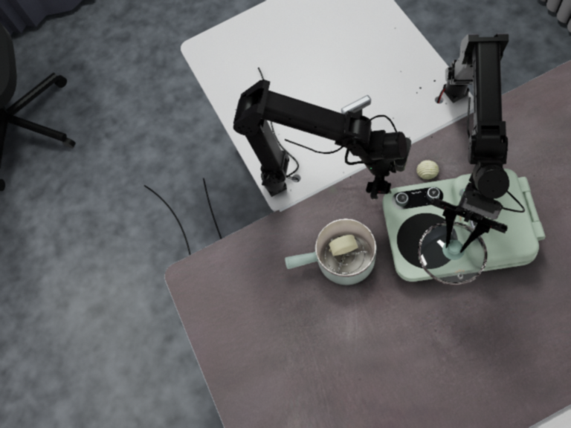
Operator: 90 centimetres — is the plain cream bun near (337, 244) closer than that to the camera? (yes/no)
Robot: no
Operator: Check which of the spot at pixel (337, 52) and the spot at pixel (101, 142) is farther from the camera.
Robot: the spot at pixel (101, 142)
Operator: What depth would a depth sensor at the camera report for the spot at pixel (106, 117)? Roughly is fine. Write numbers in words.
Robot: two hundred eighty-one centimetres
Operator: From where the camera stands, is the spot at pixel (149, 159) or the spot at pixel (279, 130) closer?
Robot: the spot at pixel (279, 130)
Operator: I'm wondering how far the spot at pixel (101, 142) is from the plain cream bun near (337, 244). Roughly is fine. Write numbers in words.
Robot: one hundred sixty-three centimetres
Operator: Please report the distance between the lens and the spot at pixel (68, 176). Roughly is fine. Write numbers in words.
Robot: two hundred seventy centimetres
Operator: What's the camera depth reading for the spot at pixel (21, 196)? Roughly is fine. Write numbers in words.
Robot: two hundred sixty-nine centimetres
